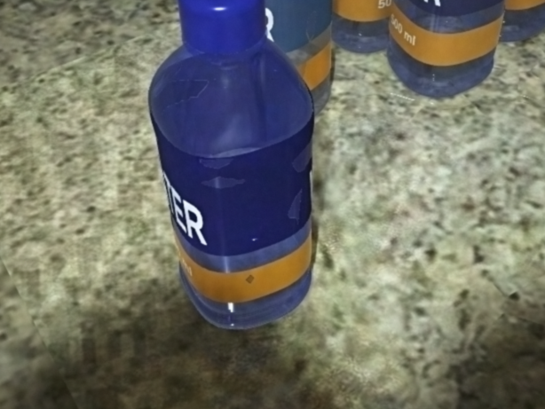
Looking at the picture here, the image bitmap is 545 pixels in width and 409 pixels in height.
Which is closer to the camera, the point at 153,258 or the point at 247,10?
the point at 247,10

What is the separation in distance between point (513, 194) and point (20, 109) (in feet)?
0.98

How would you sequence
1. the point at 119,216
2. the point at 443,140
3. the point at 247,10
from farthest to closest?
the point at 443,140 > the point at 119,216 > the point at 247,10

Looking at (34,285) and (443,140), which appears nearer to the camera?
(34,285)

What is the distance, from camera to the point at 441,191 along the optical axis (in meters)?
0.47

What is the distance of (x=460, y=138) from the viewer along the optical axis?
1.622ft

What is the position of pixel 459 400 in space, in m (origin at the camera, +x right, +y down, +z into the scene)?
(0.085, 0.090, 0.382)

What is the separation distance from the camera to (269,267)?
0.37m

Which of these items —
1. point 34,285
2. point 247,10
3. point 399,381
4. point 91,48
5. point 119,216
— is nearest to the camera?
point 247,10

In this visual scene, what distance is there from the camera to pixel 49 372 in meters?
0.40

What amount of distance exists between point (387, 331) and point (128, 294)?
0.430 ft

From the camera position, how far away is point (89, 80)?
0.54 meters

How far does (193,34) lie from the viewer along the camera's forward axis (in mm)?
296

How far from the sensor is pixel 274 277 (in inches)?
14.90

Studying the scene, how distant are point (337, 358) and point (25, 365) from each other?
148mm

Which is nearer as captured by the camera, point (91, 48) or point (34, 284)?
point (34, 284)

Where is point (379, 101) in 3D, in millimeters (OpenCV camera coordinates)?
(66, -63, 518)

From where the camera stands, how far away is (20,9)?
23.24 inches

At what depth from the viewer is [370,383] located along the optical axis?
0.39m

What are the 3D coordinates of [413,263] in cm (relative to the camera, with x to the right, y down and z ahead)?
(7.3, 3.1, 43.5)

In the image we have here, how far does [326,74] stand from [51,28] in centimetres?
20.7

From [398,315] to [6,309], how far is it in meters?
0.20

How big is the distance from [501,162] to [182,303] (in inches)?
7.86
